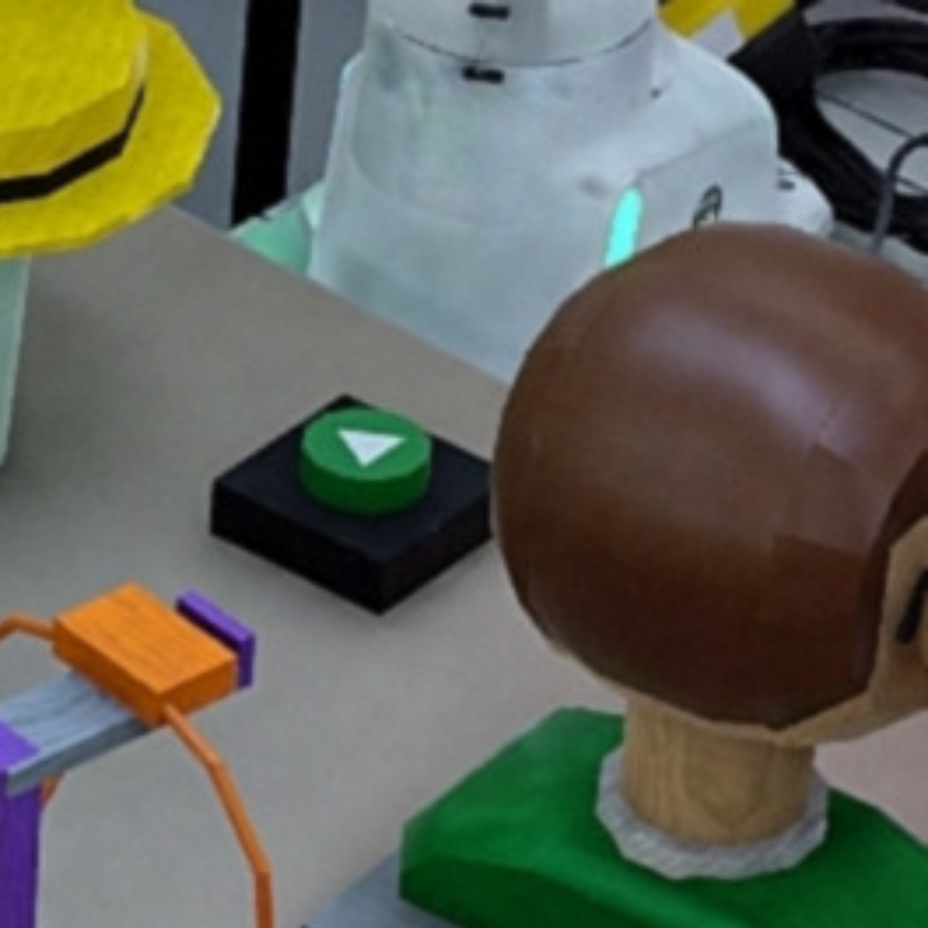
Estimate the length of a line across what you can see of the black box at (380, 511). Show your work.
Real span ≈ 8.3 cm
Endpoints: (257, 451), (468, 554)
Span in the image = √((468 − 257)² + (554 − 451)²) = 235 px
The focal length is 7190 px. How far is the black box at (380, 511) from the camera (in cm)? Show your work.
Distance from the camera = focal length × real span ÷ span in the image = 7190 × 8.3 ÷ 235 = 253.9 cm
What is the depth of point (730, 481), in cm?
215.0
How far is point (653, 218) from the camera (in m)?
2.79
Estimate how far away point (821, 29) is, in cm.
305.2
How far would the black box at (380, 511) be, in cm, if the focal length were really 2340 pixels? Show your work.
Distance from the camera = focal length × real span ÷ span in the image = 2340 × 8.3 ÷ 235 = 82.6 cm
